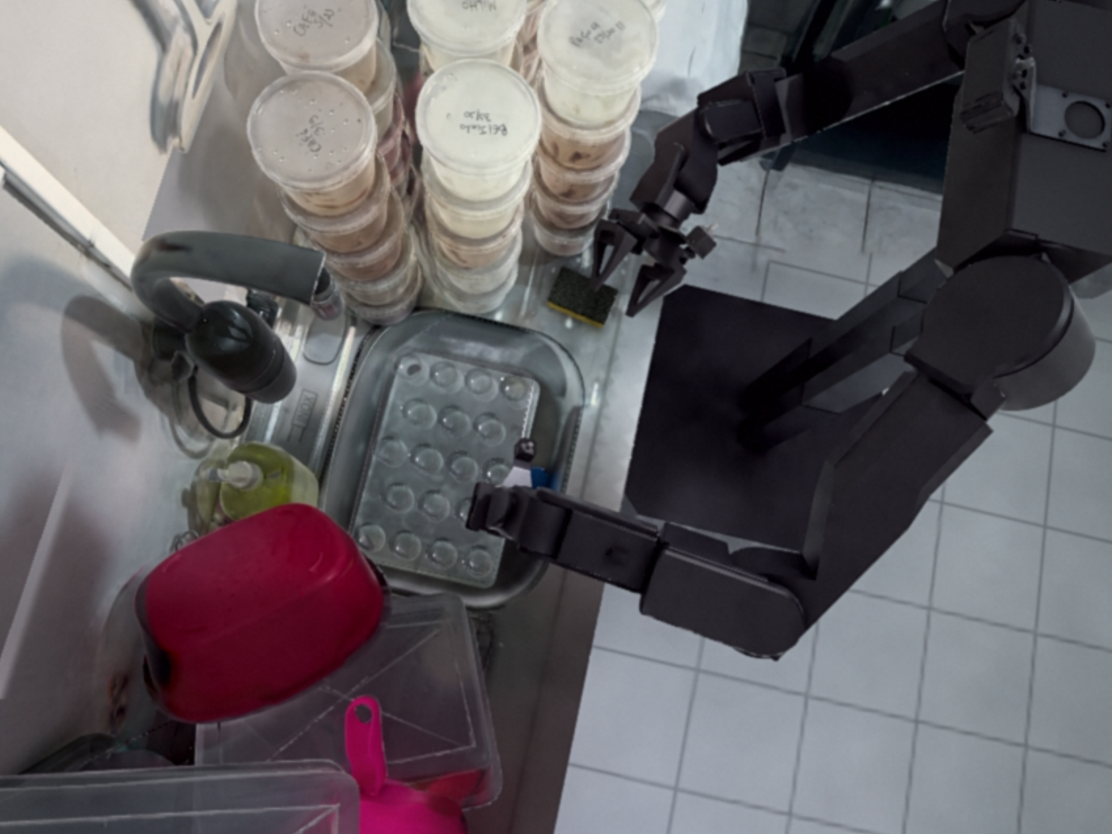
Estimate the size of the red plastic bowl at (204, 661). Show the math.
True span ≈ 23.8 cm
Edge pixels: (142, 666), (372, 561)
Span in the image = √((372 − 142)² + (666 − 561)²) = 253 px
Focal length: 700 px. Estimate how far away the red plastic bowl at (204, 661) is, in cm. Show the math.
Depth = focal length × true span ÷ span in the image = 700 × 23.8 ÷ 253 = 65.8 cm
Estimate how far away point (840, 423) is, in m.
1.726
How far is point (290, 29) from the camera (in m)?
0.687
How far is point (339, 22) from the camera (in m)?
0.691
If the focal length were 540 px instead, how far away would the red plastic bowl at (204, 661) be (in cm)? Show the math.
Depth = focal length × true span ÷ span in the image = 540 × 23.8 ÷ 253 = 50.8 cm
